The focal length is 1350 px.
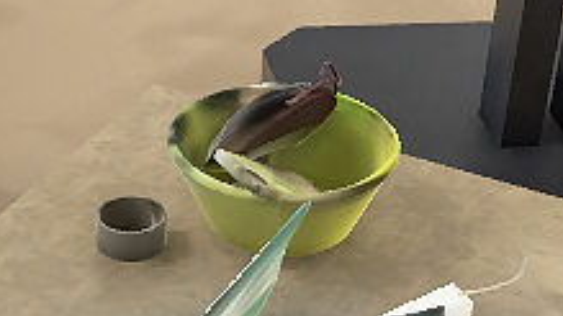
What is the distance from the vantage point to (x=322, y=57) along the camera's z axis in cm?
176.0

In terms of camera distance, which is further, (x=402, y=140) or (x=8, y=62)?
(x=8, y=62)

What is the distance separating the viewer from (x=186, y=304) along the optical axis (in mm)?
1039

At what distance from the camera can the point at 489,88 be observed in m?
1.609

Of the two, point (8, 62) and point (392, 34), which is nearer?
point (392, 34)

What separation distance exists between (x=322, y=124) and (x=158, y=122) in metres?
0.206

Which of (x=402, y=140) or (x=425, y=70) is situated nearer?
(x=402, y=140)

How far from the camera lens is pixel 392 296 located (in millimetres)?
1060

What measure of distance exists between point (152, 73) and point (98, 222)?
1.172 metres

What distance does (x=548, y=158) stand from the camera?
1573 mm

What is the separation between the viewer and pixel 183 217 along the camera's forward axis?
3.745 feet

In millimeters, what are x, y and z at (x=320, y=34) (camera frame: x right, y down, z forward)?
(52, -165, 1818)

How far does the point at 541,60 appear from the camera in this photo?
153.3 cm

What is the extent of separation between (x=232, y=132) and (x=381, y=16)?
4.686 ft

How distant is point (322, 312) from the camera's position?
1.038 metres

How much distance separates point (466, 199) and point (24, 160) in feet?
3.140

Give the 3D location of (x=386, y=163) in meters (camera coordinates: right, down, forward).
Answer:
(0.085, 0.004, 1.081)
